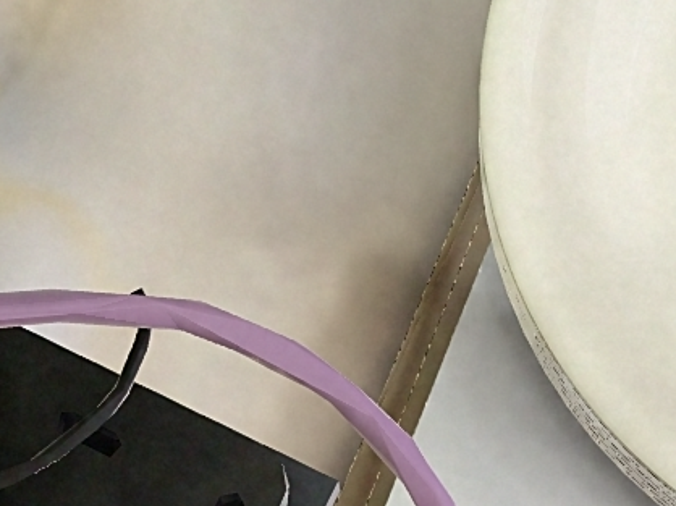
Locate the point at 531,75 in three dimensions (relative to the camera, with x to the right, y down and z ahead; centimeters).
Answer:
(6.2, -5.7, 94.1)

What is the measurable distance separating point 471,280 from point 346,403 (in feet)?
1.588

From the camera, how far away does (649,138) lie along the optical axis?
0.964 metres

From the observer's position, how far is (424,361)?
101.0 centimetres

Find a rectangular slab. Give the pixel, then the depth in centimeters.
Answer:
(452, 251), 102.6 centimeters

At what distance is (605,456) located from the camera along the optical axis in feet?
3.206

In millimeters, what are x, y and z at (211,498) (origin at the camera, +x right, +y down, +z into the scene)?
(-27, 53, 636)

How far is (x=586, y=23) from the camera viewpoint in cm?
96.0

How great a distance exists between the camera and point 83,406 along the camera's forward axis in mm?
642

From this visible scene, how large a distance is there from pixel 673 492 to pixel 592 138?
121mm

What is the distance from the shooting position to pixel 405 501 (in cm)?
97.6

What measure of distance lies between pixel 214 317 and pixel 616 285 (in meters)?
0.424

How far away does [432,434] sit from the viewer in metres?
0.981

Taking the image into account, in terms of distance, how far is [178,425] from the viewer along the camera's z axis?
0.640 metres

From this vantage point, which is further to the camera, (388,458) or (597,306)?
(597,306)

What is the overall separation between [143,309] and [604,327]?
41.3cm

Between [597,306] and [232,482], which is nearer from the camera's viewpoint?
[232,482]
